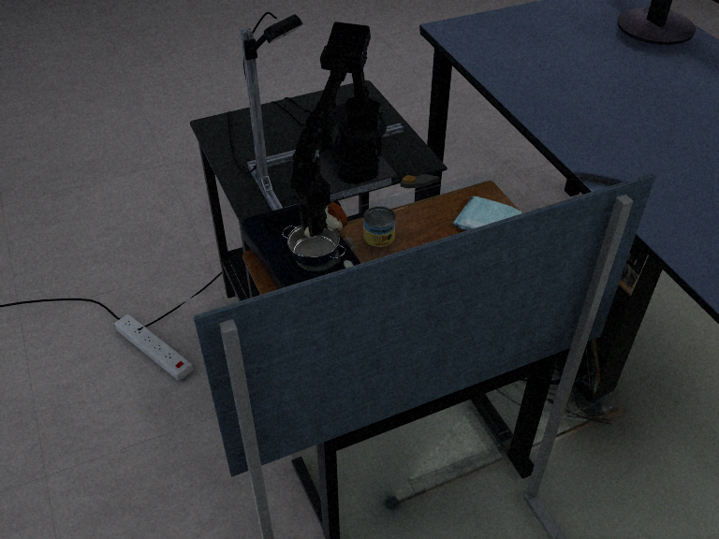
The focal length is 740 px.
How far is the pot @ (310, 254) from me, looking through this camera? roughly 4.7 feet
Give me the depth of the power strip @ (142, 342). roughly 7.1 feet
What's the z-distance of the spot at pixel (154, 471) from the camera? roughly 6.3 feet
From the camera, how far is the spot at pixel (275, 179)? roughly 5.7 feet
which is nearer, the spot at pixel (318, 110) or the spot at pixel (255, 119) the spot at pixel (318, 110)
